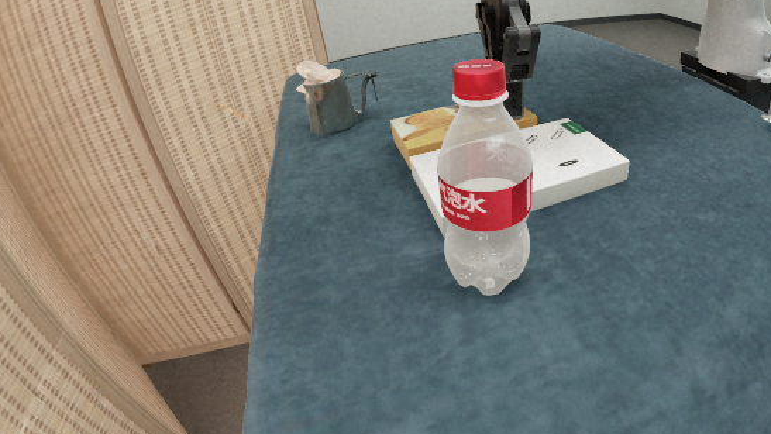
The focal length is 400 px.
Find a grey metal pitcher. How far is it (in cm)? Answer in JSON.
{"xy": [326, 109], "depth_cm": 53.9}
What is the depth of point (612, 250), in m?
0.279
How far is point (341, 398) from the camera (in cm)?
22.2
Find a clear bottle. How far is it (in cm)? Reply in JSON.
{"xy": [491, 164], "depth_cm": 21.0}
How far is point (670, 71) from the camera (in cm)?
57.3
